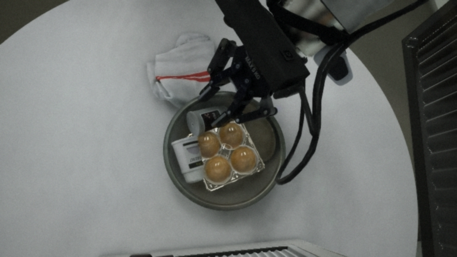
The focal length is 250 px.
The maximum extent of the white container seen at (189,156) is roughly 2.8 inches.
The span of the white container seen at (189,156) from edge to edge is 1.5 inches.
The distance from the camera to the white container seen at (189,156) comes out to 15.1 inches.
